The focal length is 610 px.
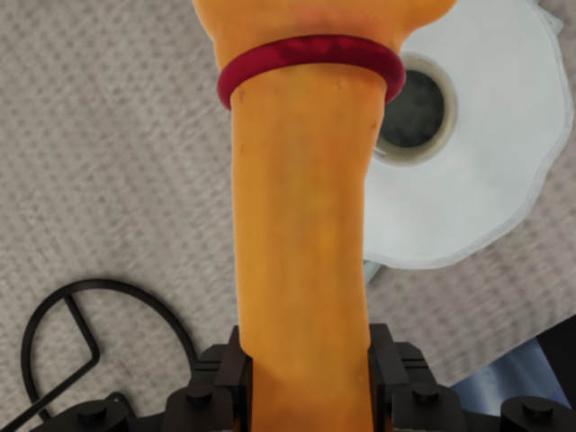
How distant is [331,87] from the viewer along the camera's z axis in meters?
0.14

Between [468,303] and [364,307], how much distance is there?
0.23 m

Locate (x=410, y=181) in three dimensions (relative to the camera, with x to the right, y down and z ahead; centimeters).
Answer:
(4.9, -1.4, 24.4)

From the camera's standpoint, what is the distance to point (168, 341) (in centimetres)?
39.9

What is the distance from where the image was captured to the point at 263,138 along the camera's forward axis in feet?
0.46

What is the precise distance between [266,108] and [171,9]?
0.821ft

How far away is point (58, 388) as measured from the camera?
35.7cm

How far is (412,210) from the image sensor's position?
24.7 centimetres

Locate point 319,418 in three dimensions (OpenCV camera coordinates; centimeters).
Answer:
(0.6, 4.1, 12.4)

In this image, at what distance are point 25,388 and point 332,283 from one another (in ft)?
1.19

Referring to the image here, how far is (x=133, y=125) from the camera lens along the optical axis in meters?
0.38

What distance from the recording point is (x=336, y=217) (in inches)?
5.35

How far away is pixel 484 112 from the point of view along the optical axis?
234 millimetres

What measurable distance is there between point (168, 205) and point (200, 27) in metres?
0.11

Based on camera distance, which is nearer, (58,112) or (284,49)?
(284,49)

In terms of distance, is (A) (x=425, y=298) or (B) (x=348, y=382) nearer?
(B) (x=348, y=382)

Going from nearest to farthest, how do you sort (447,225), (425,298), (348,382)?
1. (348,382)
2. (447,225)
3. (425,298)
